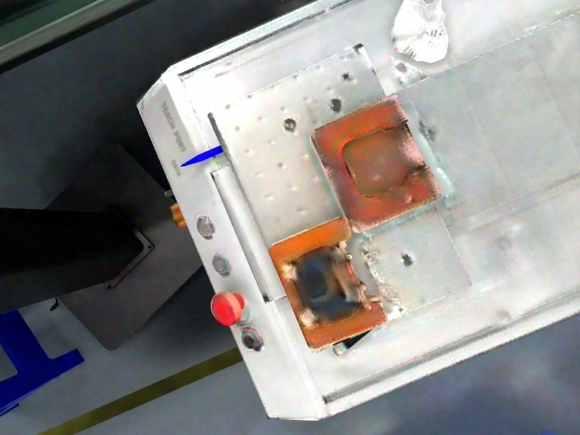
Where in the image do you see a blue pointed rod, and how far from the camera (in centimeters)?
[220,149], 28.1 centimeters

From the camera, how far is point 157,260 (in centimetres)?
97.1

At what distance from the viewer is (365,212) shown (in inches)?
8.96

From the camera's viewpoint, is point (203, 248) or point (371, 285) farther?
point (203, 248)

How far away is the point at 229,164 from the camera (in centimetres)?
24.4

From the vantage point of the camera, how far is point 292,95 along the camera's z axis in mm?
243

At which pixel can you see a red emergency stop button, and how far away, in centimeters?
[230,309], 28.2 centimeters

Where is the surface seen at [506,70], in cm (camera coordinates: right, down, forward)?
(17.5, -11.9, 24.9)

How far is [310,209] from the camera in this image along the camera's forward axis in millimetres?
241

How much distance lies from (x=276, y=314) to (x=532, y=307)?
23.0 cm

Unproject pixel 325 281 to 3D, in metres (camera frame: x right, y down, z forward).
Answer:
(0.026, 0.046, 0.220)

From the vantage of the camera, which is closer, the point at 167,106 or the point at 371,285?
the point at 371,285

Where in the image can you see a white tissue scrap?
(423,24)

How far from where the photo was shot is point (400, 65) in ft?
0.926

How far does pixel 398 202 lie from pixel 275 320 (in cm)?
15.4

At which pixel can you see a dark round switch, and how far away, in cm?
(251,339), 29.5 cm

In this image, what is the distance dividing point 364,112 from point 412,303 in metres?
0.151

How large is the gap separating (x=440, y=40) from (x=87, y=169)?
1057 millimetres

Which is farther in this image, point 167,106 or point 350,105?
point 167,106

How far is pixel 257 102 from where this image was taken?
244 mm

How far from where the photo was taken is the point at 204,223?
0.304m

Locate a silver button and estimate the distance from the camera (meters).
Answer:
(218,257), 0.303 meters
